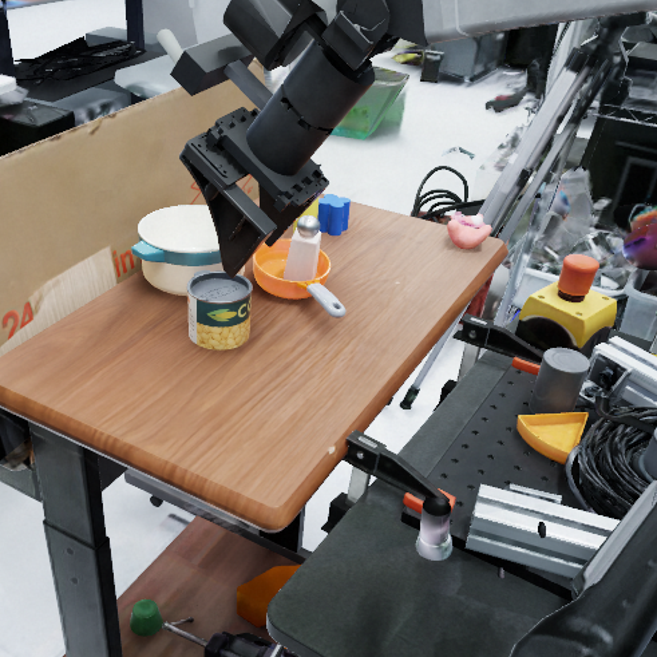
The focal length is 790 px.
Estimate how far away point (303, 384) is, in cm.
75.9
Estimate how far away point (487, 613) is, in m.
0.605
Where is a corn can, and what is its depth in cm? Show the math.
Pixel: (205, 321)
Edge pixels: (188, 321), (249, 321)
Size in the image = 249 - 188 = 61 px
Real size ≈ 6.2 cm
Depth = focal length × real size / size in the image = 790 × 6.2 / 61 = 80.3 cm
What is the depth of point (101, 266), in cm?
92.2
